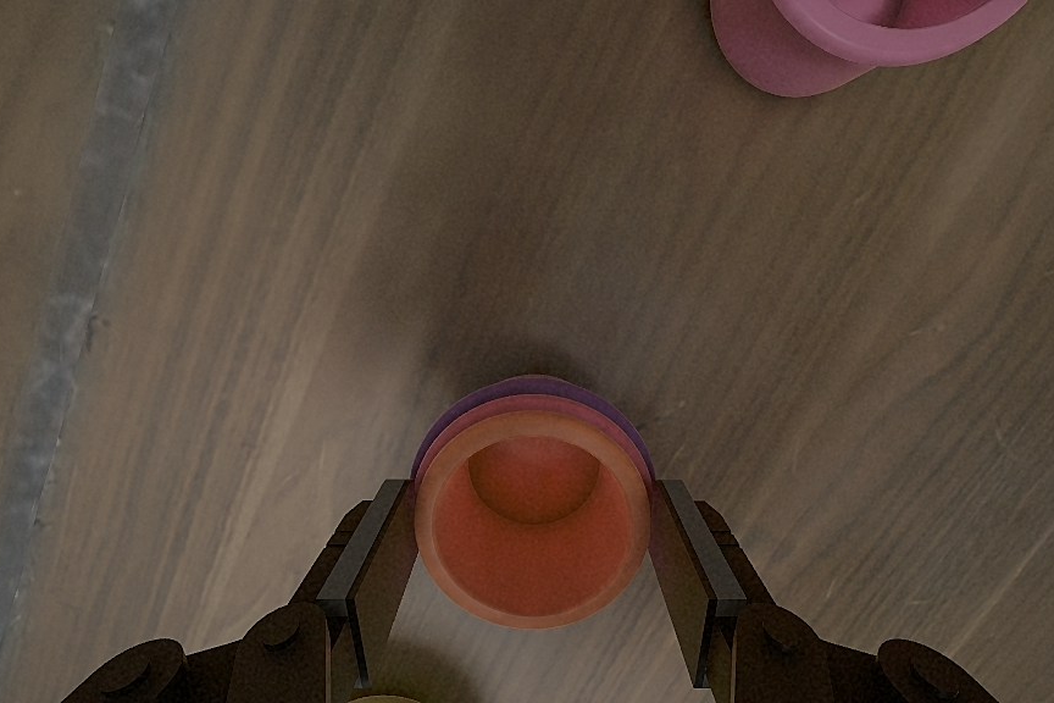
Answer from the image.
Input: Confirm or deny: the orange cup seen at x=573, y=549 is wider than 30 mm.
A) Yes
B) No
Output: A) Yes
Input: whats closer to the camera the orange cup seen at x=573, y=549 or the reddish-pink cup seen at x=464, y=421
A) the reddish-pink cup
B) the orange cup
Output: A) the reddish-pink cup
